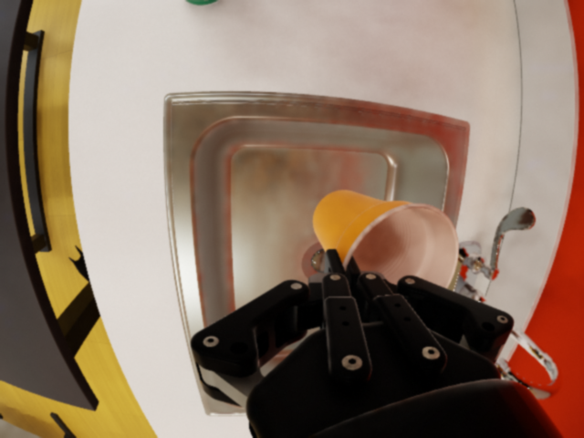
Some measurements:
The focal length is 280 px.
(1) Can you tell if the surface at 478,358 is more than 5 centimeters away from the camera? Yes or no?
Solution: Yes
(2) Estimate depth: the surface at 61,96.
Solution: ~76.6 centimeters
(3) which one is more distant the surface at 337,315 or the surface at 227,130
Solution: The surface at 227,130
(4) Camera distance of the surface at 440,278?
Solution: ~17.2 centimeters
(5) what is distance of the surface at 327,23 to the camera
Solution: ~23.7 centimeters
